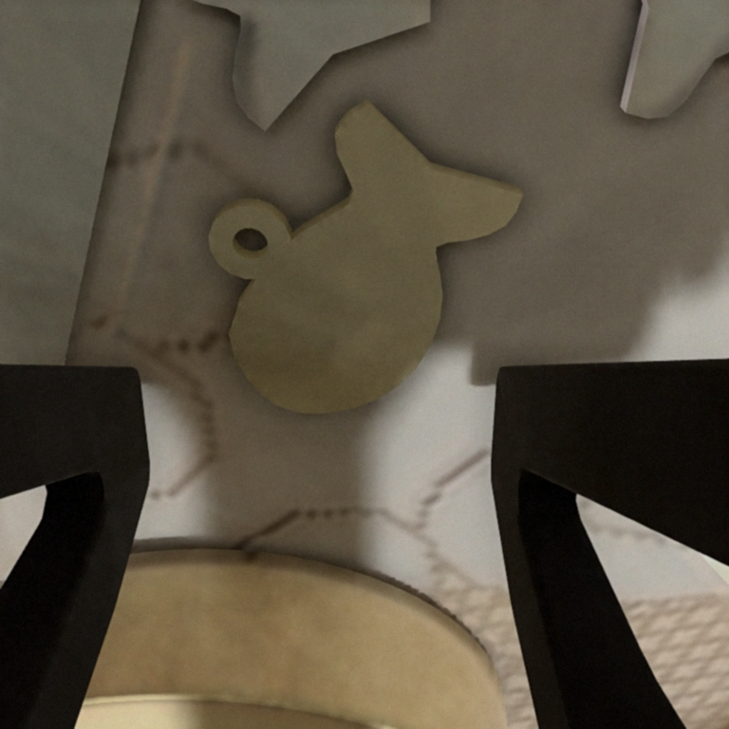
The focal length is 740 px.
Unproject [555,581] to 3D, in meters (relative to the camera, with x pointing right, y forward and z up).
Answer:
(0.017, 0.066, -0.020)

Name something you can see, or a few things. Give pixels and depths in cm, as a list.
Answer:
- pale yellow fish-shaped tag (336,331): 9.0 cm

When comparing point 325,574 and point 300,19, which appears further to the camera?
point 325,574

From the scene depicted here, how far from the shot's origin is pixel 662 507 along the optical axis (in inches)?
1.61

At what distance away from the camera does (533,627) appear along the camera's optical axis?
0.07 metres

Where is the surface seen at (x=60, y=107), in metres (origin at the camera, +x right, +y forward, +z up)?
(-0.030, 0.074, 0.026)

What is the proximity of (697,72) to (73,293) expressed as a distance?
0.07 m

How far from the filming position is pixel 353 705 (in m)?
0.10

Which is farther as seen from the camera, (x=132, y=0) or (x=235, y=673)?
(x=235, y=673)

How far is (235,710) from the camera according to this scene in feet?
0.33

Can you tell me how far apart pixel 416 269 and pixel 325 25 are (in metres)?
0.03

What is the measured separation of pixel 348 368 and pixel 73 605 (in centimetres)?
4.2

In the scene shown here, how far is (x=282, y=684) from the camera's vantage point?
103 millimetres

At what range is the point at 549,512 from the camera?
2.83 inches

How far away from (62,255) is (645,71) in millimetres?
65

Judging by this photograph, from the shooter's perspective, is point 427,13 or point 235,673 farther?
point 235,673

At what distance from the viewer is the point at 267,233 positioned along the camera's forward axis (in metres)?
0.08

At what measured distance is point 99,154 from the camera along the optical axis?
3.02 inches
